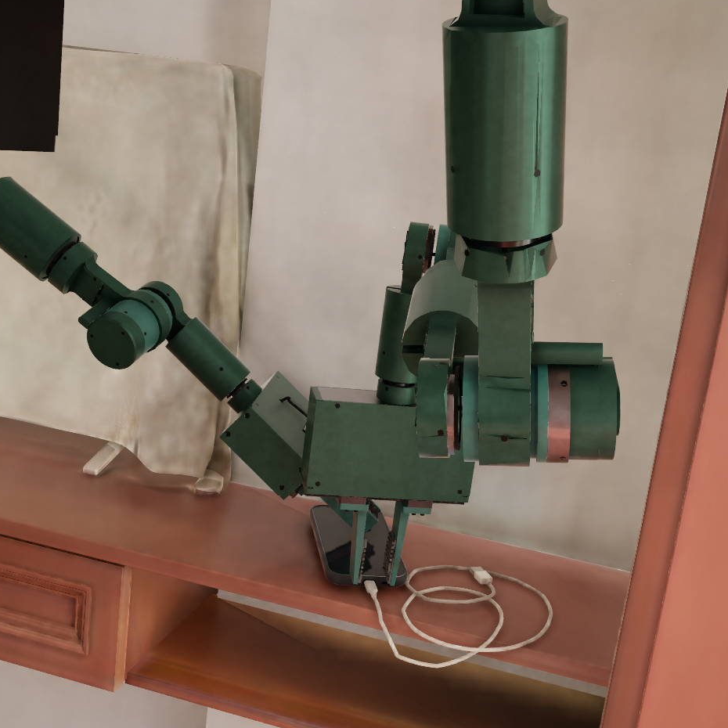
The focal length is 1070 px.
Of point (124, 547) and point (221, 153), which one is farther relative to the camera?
point (221, 153)

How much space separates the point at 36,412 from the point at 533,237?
85.4 centimetres

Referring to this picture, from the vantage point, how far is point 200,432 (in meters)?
1.210

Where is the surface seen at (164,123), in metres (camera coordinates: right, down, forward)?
(-0.220, -0.265, 1.179)

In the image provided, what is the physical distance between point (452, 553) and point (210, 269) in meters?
0.408

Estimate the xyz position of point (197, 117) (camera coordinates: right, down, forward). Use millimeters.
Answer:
(-182, -269, 1168)

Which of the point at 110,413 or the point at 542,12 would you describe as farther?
the point at 110,413

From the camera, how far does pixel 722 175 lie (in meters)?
0.712

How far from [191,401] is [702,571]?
0.630 m

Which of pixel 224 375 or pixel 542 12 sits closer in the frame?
pixel 542 12

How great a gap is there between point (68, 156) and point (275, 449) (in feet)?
1.495

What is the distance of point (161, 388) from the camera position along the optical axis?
3.932ft

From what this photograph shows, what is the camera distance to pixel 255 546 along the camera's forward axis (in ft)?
3.546

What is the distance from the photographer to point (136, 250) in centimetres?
120.9

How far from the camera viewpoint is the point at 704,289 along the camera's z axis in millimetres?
730

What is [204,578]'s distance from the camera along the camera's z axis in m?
1.020

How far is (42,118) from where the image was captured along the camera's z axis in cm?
64.4
